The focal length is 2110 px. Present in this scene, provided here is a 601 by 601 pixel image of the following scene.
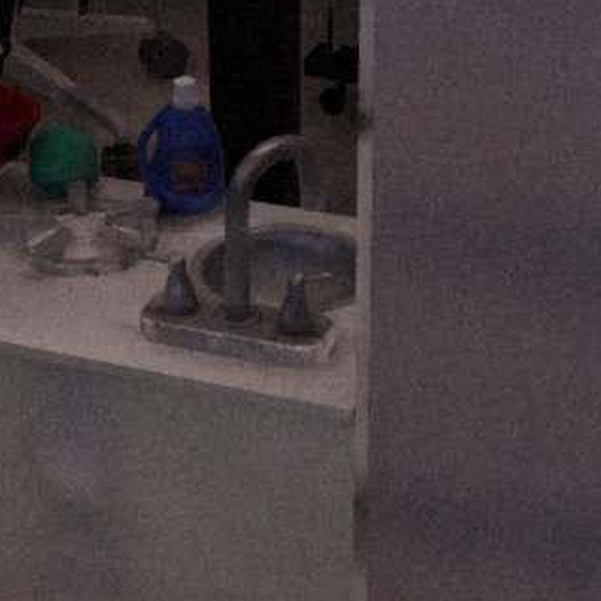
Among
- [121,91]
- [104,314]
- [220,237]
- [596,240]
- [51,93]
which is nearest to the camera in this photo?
[596,240]

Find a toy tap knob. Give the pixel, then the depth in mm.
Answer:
[172,303], 1682 mm

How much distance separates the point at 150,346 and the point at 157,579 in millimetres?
210

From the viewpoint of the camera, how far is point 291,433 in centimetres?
164.2

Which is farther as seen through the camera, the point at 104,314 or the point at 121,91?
the point at 121,91

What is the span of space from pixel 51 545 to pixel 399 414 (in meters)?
0.36

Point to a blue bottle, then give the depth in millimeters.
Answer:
[188, 154], 1841 millimeters

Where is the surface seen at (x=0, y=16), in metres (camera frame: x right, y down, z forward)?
(-0.254, -0.241, 1.775)

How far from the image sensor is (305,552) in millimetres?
1693

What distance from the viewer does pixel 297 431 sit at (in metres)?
1.64

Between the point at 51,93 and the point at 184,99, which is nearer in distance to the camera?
the point at 184,99

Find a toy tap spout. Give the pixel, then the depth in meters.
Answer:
[235,248], 1.644 meters

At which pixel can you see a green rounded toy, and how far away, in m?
(80, 157), 1.886 m

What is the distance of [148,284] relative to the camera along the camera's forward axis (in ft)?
5.81

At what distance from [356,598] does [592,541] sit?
21.2 cm

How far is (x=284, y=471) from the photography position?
166.1cm

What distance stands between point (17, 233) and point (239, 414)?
30.2cm

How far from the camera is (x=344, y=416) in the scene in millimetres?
1607

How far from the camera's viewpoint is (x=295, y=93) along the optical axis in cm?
212.7

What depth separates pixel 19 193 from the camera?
1.92 meters

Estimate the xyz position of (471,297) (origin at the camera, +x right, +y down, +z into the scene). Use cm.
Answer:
(12.2, -0.2, 151.8)
